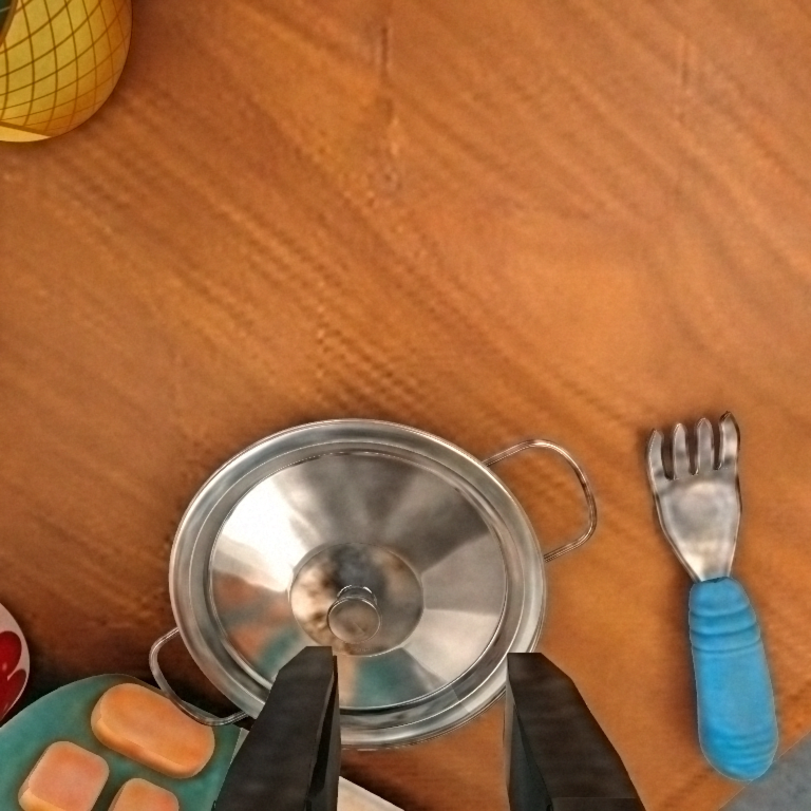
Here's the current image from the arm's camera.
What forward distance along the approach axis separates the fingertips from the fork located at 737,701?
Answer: 4.3 centimeters or so.
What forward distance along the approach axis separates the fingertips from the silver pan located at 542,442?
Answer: 3.5 centimeters or so.
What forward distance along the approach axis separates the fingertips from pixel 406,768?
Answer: 6.1 centimeters or so.
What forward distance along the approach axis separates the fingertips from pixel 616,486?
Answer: 6.1 centimeters or so.
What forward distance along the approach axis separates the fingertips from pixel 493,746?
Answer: 6.1 centimeters or so.
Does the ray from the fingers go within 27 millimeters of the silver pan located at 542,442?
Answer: no
